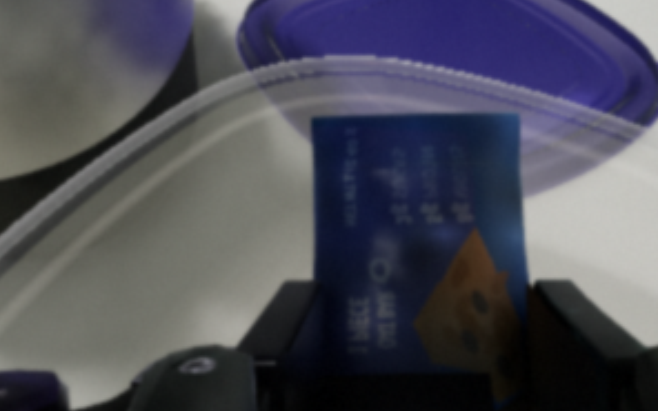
For the spot at 459,123 versus the spot at 345,396, closer to the camera is the spot at 345,396.
For the spot at 592,318 versus the spot at 345,227, closer to the camera is the spot at 592,318.
For the spot at 158,7 versus the spot at 403,376, closer to the camera is the spot at 403,376.
The spot at 461,225 has a depth from the camera of 4 inches.
The straight-line distance between the spot at 345,227 and the spot at 461,225 is 1 inch.
